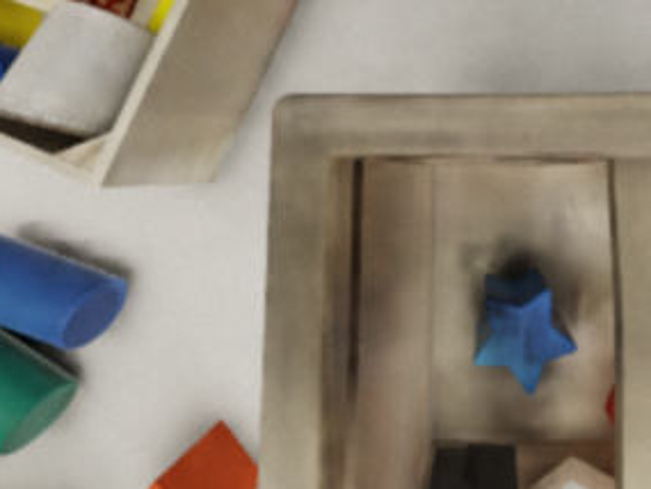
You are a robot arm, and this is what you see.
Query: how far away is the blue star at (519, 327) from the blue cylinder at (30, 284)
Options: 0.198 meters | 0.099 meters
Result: 0.198 meters
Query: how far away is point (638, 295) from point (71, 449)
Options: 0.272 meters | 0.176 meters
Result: 0.272 meters
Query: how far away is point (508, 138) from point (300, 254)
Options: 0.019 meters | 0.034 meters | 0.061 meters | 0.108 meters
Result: 0.034 meters
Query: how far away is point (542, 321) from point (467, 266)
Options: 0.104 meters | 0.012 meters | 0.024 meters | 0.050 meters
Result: 0.050 meters
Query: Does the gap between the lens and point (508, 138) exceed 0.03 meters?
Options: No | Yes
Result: Yes
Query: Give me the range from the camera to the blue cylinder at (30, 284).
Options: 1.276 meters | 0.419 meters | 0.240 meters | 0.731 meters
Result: 0.240 meters
